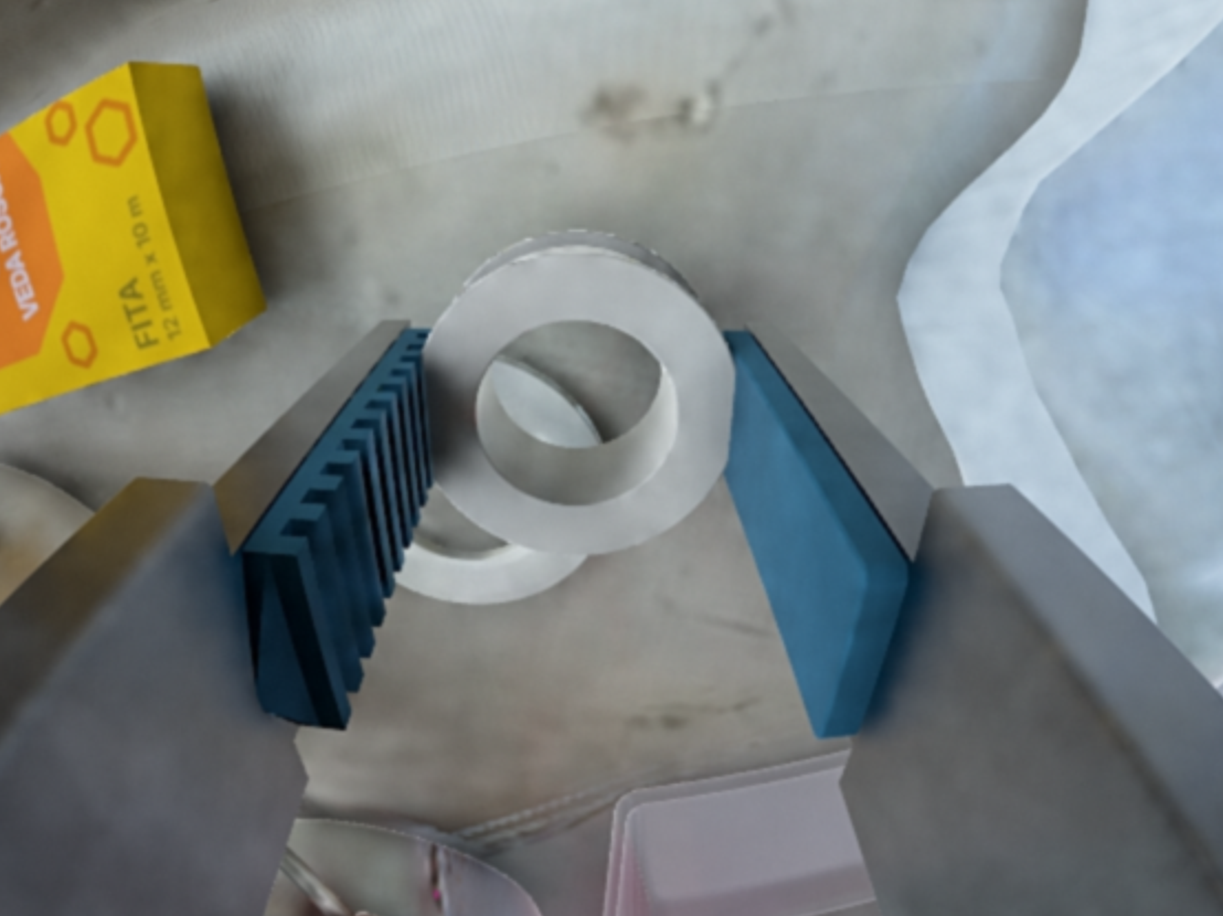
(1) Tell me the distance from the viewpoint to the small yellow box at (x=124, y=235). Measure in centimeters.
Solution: 8.4 centimeters
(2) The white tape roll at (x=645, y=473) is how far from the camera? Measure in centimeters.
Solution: 8.1 centimeters
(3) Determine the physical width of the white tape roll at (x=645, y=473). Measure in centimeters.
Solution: 3.4 centimeters
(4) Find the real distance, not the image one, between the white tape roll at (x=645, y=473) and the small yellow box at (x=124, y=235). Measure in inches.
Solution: 3.2 inches
